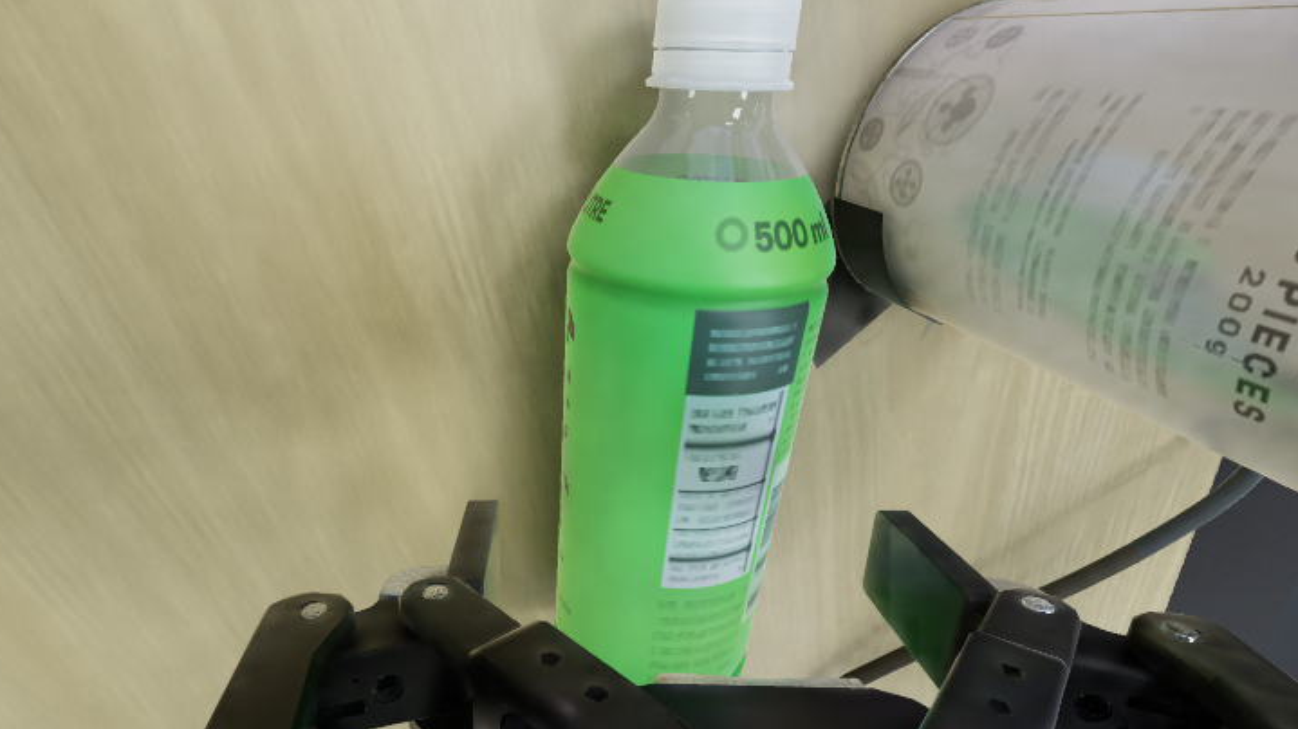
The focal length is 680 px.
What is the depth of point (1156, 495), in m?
0.33
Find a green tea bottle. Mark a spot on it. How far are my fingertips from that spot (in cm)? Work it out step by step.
Where the fingertips would meet: at (676, 515), depth ≈ 17.2 cm
Green tea bottle: at (719, 385), depth ≈ 15.6 cm
Ahead = object depth - fingertip depth = 15.6 - 17.2 = -1.6 cm
Right of the fingertips ≈ 0.7 cm
Down from the fingertips ≈ -3.2 cm
Distance = sqrt(ahead^2 + right^2 + down^2) = sqrt((-1.6)^2 + 0.7^2 + (-3.2)^2) = 3.6 cm
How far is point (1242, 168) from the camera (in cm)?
11.3
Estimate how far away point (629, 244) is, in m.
0.15
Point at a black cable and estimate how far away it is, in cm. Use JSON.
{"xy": [1141, 551], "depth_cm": 29.6}
